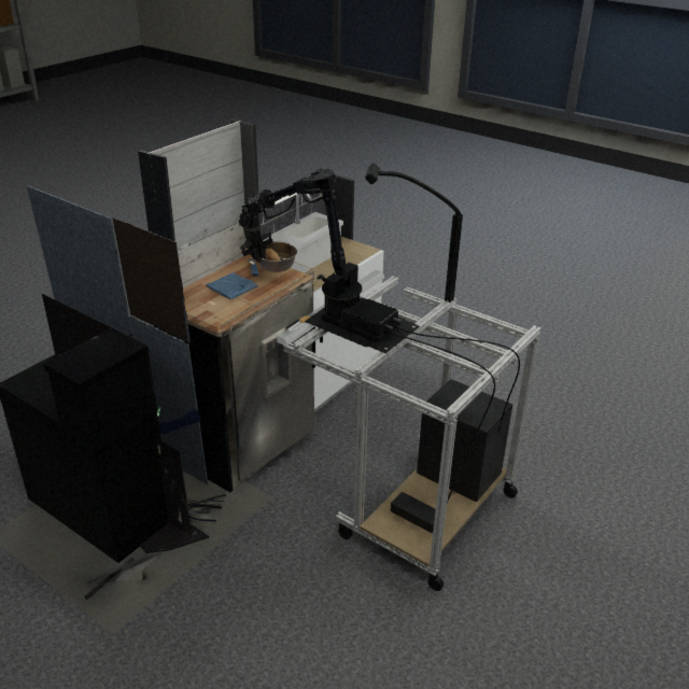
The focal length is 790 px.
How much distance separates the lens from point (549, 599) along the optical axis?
2087 millimetres

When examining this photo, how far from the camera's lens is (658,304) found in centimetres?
341.2

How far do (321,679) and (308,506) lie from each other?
1.892 feet

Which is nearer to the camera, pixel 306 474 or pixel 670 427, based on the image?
pixel 306 474

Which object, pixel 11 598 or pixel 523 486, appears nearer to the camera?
pixel 11 598

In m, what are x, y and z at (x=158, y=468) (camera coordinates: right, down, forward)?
(-0.511, 0.342, 2.165)

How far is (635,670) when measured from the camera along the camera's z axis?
191.3 centimetres

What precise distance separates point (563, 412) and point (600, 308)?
2.624 feet

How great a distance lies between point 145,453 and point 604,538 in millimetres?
1319

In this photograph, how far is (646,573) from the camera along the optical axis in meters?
2.165

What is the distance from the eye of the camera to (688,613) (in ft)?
6.746

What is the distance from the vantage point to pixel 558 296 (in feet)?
11.332

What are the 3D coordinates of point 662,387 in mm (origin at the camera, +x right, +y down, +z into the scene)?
(1173, 157, 2899)

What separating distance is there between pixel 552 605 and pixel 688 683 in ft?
1.164

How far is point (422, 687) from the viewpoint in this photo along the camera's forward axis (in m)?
1.865

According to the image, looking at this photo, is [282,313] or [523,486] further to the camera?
[523,486]

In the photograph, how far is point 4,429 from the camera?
263.7 cm
